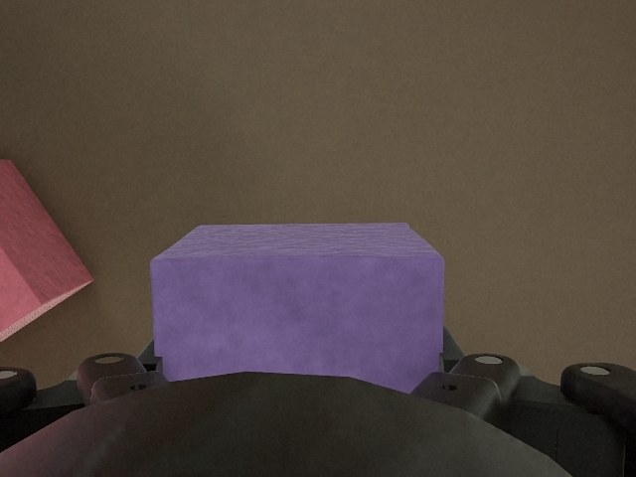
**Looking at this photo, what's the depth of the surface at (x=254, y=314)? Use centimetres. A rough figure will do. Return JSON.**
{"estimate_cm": 15}

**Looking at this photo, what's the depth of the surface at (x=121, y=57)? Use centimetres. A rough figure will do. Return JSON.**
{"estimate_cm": 29}

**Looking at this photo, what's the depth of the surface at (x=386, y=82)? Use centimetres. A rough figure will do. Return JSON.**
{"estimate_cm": 29}

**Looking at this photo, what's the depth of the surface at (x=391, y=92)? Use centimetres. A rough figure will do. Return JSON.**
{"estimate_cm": 29}

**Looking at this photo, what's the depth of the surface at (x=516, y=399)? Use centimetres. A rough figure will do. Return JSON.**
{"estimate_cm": 13}

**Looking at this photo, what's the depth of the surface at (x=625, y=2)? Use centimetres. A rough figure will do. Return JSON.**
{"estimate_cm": 29}

